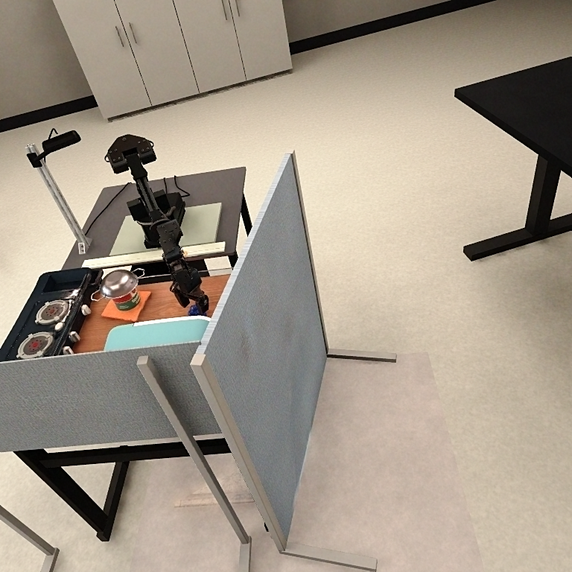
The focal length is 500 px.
- Please estimate how far the orange cloth located at column 108, row 310 lies from the silver metal pan located at column 126, row 281.
- That's roughly 0.1 metres.
- Distance of the orange cloth located at column 108, row 310 from the lens?
- It's 1.3 metres away.
- From the camera's point of view, is the silver metal pan located at column 126, row 281 more than 0.8 metres away? Reply YES or NO.
- YES
- Tell me if point column 425, row 174 is farther away than point column 324, row 309. Reply YES or NO.
- YES
